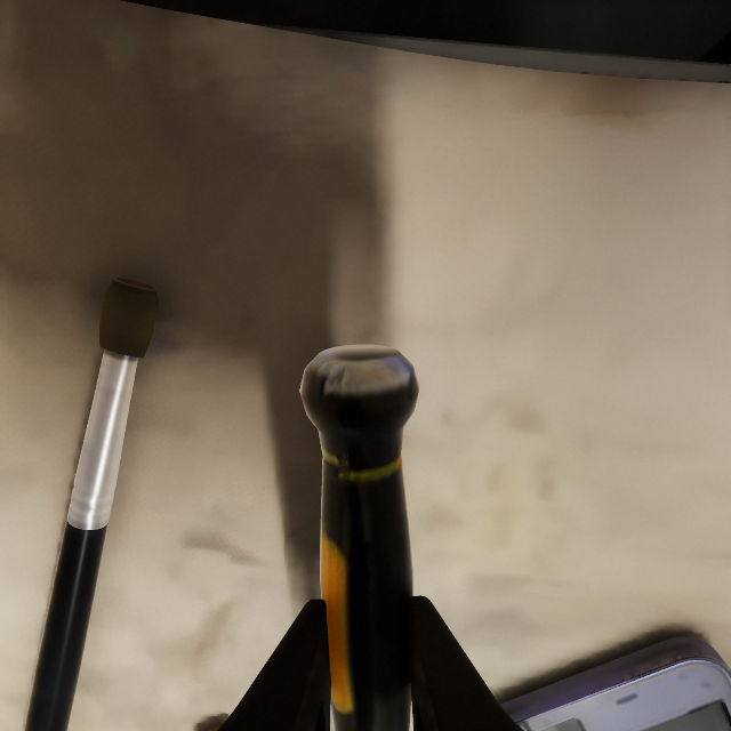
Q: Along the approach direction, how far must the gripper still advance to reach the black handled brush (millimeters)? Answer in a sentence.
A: I'd say 54 mm.
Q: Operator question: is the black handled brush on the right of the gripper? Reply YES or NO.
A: NO
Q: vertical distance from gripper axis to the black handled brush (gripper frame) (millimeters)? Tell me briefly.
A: Around 36 mm up, I think.
